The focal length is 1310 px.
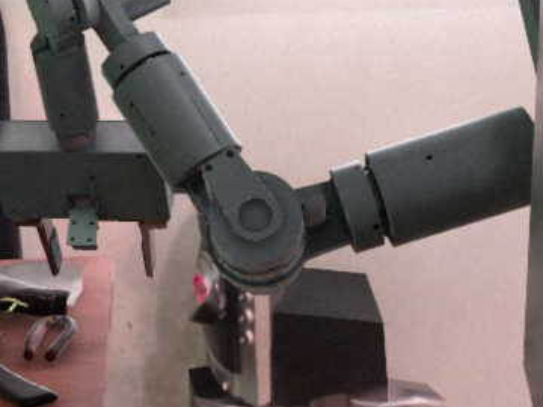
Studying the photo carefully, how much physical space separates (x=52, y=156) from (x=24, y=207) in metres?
0.074

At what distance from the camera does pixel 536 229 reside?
2.386ft

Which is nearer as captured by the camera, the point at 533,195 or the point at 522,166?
the point at 533,195

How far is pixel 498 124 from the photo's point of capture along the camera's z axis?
0.953 m

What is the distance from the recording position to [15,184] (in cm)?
117.9

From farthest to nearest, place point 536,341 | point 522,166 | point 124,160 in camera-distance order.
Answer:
point 124,160
point 522,166
point 536,341

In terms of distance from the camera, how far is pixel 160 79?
1.023 m

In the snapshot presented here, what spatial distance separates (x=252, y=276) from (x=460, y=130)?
185 millimetres

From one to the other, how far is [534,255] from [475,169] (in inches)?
8.38

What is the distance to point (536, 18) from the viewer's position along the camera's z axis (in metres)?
0.939

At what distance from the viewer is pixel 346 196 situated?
0.940 m

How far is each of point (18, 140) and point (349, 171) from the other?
0.352 m

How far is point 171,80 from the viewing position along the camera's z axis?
1.025 meters

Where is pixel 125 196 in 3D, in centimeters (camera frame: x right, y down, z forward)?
(-13.2, -0.6, 117.9)

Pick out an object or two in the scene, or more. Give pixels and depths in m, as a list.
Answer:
- pliers (70,332): 1.322 m

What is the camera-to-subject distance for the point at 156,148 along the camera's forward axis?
3.356 ft

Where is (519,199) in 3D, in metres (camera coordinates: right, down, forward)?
(0.179, -0.003, 0.954)
